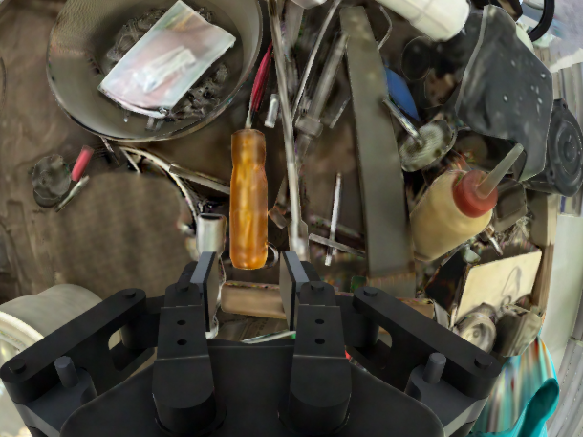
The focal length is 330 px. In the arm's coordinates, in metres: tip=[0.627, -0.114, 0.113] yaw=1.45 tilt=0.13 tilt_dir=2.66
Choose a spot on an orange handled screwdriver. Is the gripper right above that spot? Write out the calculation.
Orange handled screwdriver: at (249, 247)
Where the gripper would land: (244, 247)
Offset right in the image ≈ 0.004 m
Offset up in the image ≈ 0.000 m
Image right, in the arm's axes = (cos(yaw), sin(yaw)) = (cos(1.45), sin(1.45)) = (0.121, 0.993)
Image up, in the arm's axes = (-sin(yaw), cos(yaw)) = (-0.993, 0.121)
Move = offset right * image right + offset up * image up = 0.004 * (0.121, 0.993) + 0.000 * (-0.993, 0.121) = (0.000, 0.004) m
Goal = tip + move = (0.627, -0.114) + (0.000, 0.004) = (0.627, -0.110) m
Length of the move = sqrt(0.000^2 + 0.004^2) = 0.004 m
Lined up (within 0.02 m)? 0.004 < 0.02, so yes
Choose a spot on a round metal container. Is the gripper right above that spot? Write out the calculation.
Round metal container: at (76, 95)
Where the gripper would land: (244, 247)
Offset right in the image ≈ -0.117 m
Offset up in the image ≈ 0.109 m
Image right, in the arm's axes = (cos(yaw), sin(yaw)) = (cos(1.45), sin(1.45)) = (0.121, 0.993)
Image up, in the arm's axes = (-sin(yaw), cos(yaw)) = (-0.993, 0.121)
Move = offset right * image right + offset up * image up = -0.117 * (0.121, 0.993) + 0.109 * (-0.993, 0.121) = (-0.122, -0.103) m
Goal = tip + move = (0.627, -0.114) + (-0.122, -0.103) = (0.505, -0.217) m
Length of the move = sqrt((-0.122)^2 + (-0.103)^2) = 0.160 m
Lined up (within 0.02 m)? 0.160 >= 0.02, so no
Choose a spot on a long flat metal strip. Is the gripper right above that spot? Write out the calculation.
Long flat metal strip: at (397, 276)
Where the gripper would land: (244, 247)
Offset right in the image ≈ 0.106 m
Offset up in the image ≈ -0.020 m
Image right, in the arm's axes = (cos(yaw), sin(yaw)) = (cos(1.45), sin(1.45)) = (0.121, 0.993)
Image up, in the arm's axes = (-sin(yaw), cos(yaw)) = (-0.993, 0.121)
Move = offset right * image right + offset up * image up = 0.106 * (0.121, 0.993) + (-0.020) * (-0.993, 0.121) = (0.033, 0.103) m
Goal = tip + move = (0.627, -0.114) + (0.033, 0.103) = (0.660, -0.011) m
Length of the move = sqrt(0.033^2 + 0.103^2) = 0.108 m
Lined up (within 0.02 m)? 0.108 >= 0.02, so no
